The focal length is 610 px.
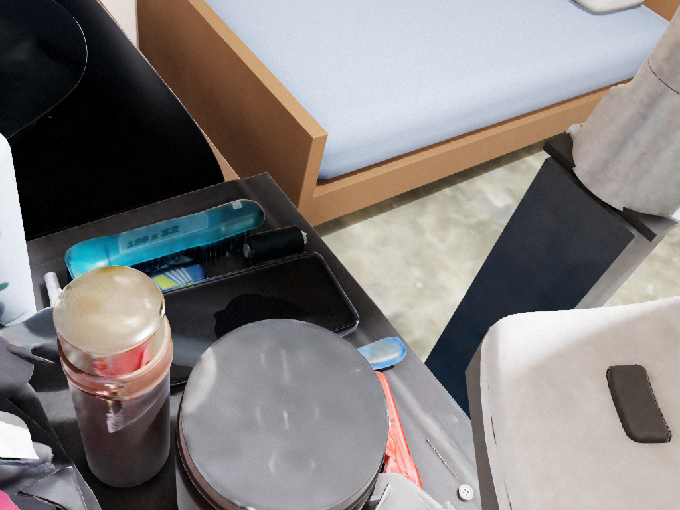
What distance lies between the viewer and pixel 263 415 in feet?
1.075

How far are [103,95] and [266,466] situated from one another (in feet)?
1.076

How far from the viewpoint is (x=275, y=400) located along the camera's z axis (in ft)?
1.098

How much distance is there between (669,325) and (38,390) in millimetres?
414

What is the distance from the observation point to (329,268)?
1.784 feet

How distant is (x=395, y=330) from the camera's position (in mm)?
538

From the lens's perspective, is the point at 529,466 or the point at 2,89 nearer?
the point at 529,466

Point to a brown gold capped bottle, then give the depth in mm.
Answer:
[107,404], 314 mm

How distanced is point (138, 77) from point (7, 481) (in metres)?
0.324

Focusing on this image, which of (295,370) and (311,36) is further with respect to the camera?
(311,36)

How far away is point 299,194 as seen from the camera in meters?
1.708

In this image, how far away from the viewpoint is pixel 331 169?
171.5cm

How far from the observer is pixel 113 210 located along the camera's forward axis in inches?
22.41

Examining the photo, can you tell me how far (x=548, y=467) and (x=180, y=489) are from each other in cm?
26.9

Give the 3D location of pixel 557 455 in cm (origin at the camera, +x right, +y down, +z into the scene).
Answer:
(4.9, 4.6, 13.9)

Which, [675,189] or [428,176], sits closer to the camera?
[675,189]

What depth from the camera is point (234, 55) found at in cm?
174.0

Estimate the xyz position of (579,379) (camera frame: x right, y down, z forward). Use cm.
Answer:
(6.0, 3.1, 15.3)
